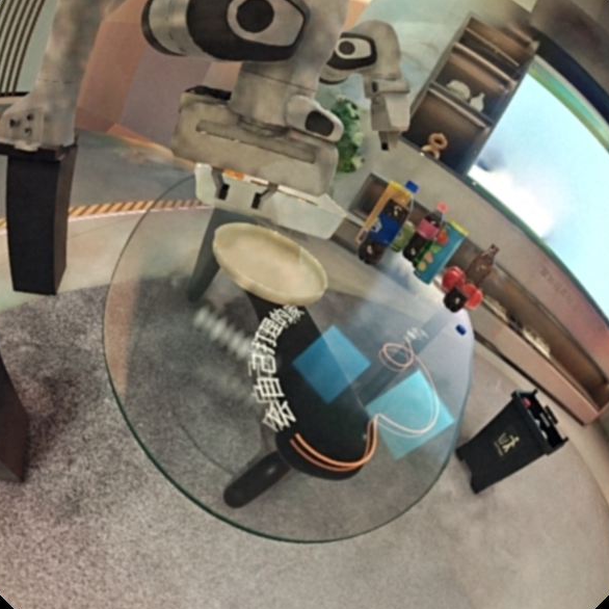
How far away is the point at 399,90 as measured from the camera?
16.42 inches

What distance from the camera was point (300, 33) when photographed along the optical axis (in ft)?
0.568

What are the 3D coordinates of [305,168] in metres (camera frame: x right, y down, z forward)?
(0.001, -0.156, 0.314)

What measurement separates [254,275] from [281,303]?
0.060m

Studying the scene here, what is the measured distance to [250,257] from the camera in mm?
445

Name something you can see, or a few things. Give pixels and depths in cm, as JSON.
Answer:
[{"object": "dark drink bottle", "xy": [390, 230], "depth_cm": 63.0}, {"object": "beige round plate", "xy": [259, 269], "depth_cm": 42.7}, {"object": "plastic bottle", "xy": [472, 285], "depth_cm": 69.1}, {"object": "blue canister", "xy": [453, 235], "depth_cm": 74.5}, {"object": "black trash bin", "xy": [507, 437], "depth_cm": 71.5}]

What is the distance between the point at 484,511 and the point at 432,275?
32.96 inches

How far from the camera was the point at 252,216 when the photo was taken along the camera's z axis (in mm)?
576

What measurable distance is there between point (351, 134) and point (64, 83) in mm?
1251

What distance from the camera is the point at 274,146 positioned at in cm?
29.6

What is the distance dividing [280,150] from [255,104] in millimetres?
68

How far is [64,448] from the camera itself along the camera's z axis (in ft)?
1.217

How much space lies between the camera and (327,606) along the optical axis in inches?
13.89

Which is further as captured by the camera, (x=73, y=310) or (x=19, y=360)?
(x=73, y=310)

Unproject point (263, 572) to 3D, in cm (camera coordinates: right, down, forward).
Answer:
(-7.5, 49.5, 38.0)

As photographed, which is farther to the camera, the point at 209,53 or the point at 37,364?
the point at 37,364

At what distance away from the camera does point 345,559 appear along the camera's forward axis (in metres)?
0.456

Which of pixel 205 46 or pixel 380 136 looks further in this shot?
pixel 380 136
